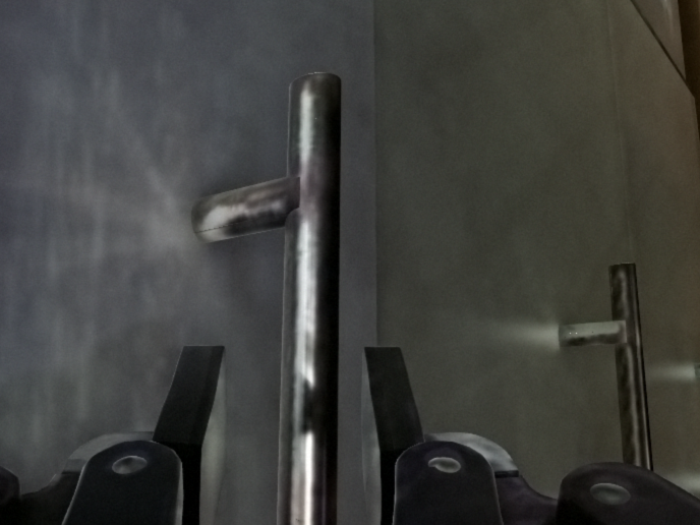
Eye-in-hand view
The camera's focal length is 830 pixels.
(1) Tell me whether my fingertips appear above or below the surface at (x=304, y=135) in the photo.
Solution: below
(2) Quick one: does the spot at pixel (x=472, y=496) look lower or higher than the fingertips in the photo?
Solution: lower
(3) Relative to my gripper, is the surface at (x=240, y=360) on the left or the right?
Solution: left
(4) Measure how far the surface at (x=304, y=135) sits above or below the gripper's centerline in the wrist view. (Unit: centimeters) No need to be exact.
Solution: up by 4
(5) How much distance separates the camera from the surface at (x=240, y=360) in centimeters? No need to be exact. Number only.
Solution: 19
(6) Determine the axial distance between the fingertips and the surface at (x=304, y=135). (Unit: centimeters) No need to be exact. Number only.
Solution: 3
